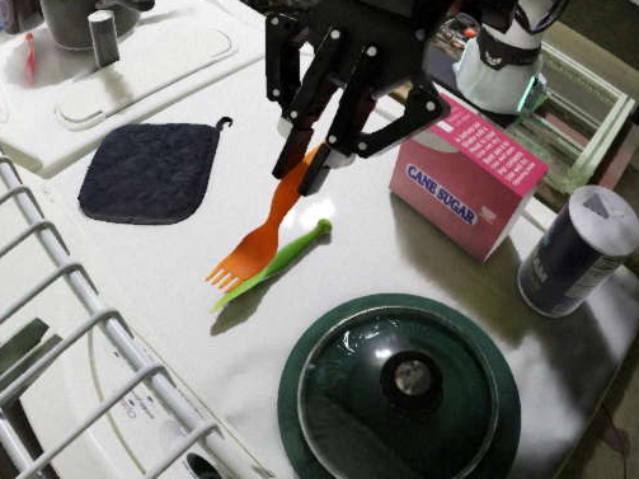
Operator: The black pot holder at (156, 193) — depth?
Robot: Roughly 21.4 inches.
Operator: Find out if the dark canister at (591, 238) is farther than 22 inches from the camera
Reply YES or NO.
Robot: NO
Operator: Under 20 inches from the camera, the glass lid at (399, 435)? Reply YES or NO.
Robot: YES
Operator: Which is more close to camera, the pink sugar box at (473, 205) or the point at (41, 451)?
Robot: The pink sugar box at (473, 205) is in front.
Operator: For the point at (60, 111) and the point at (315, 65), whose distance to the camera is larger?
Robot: The point at (60, 111) is the farther one.
